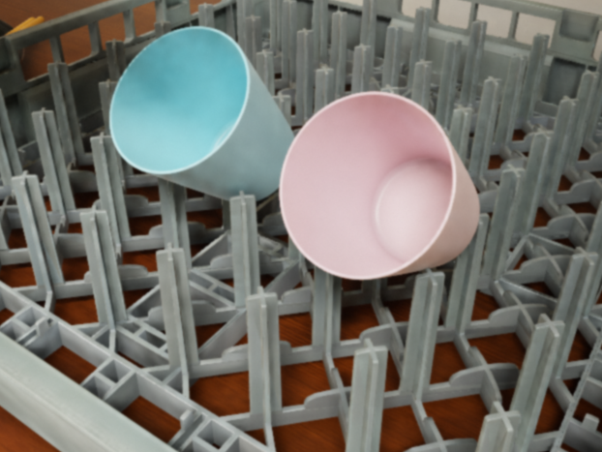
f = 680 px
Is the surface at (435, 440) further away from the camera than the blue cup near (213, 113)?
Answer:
No.
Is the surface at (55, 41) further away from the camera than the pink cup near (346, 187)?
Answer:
Yes.
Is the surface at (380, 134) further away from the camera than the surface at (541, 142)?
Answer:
No.
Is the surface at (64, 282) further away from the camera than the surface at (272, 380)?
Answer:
Yes.
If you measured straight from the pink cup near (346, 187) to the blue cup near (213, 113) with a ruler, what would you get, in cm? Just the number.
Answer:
10.3
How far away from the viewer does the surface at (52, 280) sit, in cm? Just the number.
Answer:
40.2
